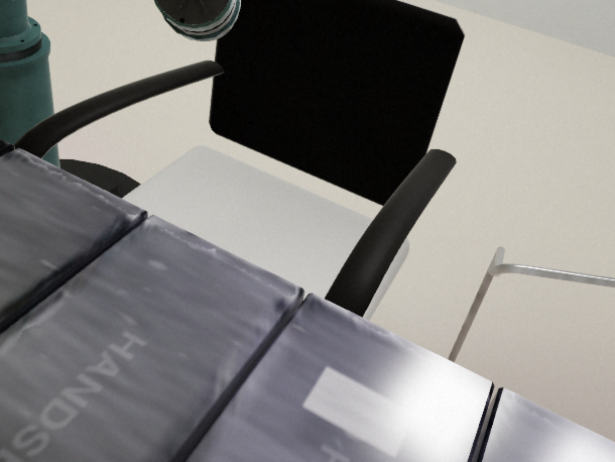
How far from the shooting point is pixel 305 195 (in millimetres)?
1170

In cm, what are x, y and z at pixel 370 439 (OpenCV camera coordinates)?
(1.9, 6.3, 20.1)

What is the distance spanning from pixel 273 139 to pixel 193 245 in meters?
0.921

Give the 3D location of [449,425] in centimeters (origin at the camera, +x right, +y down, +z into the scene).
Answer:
(4.5, 6.1, 21.0)

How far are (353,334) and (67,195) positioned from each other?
130 mm

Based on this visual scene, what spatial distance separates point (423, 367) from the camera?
0.226 meters

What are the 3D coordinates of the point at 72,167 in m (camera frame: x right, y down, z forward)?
(-0.519, -0.139, 1.391)

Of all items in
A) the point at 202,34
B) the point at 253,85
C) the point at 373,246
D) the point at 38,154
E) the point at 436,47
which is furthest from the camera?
the point at 253,85

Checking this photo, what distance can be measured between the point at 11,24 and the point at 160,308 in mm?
820

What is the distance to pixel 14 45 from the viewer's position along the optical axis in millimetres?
886

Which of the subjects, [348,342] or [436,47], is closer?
[348,342]

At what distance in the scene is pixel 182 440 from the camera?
190 millimetres

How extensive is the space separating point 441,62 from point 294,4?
0.251 metres

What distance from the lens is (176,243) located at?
9.91 inches

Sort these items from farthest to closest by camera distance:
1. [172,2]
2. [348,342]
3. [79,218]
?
[172,2] → [79,218] → [348,342]

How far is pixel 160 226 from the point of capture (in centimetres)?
25.8

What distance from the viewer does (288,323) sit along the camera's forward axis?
0.231 meters

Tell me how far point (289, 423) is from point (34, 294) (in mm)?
97

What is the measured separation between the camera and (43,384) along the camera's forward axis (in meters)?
0.195

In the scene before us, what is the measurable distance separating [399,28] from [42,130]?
53.3cm

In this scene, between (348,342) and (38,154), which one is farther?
(38,154)

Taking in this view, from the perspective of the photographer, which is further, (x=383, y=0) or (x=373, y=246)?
(x=383, y=0)

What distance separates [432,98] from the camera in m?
0.982
